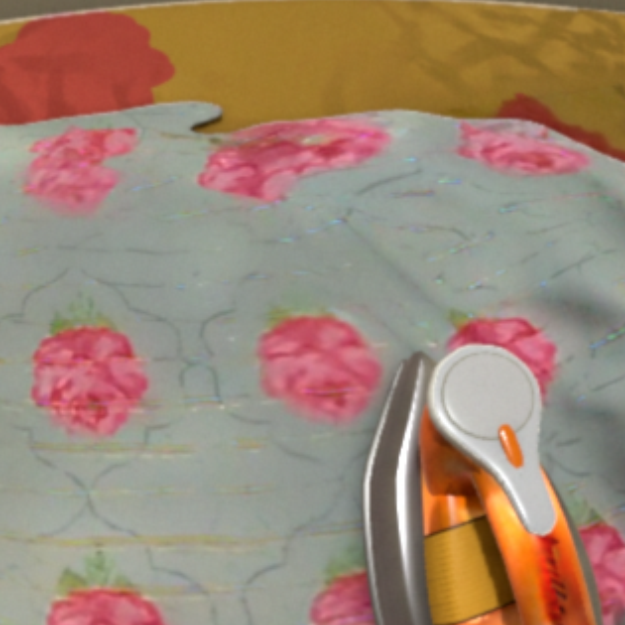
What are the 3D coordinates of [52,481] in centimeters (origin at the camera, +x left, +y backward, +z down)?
(15.1, -31.9, 10.3)

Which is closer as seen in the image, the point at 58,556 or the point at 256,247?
the point at 58,556

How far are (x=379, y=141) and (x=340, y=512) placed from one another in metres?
0.262

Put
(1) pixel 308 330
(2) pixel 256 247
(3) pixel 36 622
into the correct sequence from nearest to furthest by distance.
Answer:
(3) pixel 36 622 < (1) pixel 308 330 < (2) pixel 256 247

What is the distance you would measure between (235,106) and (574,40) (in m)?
0.398

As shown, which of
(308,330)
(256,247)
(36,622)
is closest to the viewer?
(36,622)

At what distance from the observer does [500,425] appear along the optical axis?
0.802ft

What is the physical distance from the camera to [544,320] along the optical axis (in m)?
0.379

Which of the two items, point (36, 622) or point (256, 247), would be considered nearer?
point (36, 622)

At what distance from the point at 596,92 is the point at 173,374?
0.491 m

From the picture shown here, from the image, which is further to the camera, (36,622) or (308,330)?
(308,330)

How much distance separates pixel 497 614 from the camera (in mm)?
249

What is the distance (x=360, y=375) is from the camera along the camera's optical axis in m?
0.370

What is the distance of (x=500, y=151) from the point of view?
1.431ft

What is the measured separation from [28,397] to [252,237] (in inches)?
7.38

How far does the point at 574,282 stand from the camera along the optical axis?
36.4 centimetres

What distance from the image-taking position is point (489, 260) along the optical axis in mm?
397

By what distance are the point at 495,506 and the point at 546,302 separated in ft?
0.608

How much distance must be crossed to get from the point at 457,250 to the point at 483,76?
22.6 cm

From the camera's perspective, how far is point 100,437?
0.335 metres

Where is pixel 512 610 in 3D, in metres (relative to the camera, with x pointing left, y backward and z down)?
(-0.097, -0.250, 0.143)

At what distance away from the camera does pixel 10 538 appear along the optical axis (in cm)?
29.9

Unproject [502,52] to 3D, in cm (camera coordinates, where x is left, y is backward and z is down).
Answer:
(-20.0, -54.5, -26.0)
